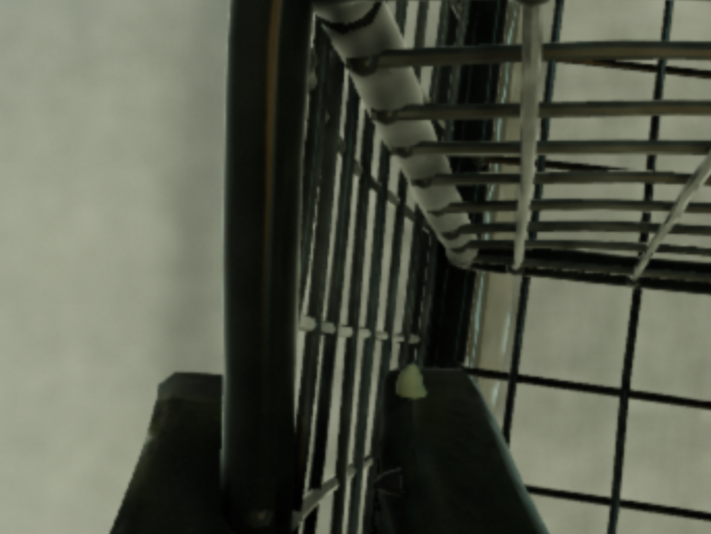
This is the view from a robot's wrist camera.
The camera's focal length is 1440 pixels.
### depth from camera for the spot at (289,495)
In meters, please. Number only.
0.076

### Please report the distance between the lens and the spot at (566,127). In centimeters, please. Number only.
21.7

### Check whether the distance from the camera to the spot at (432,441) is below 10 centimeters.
Yes.

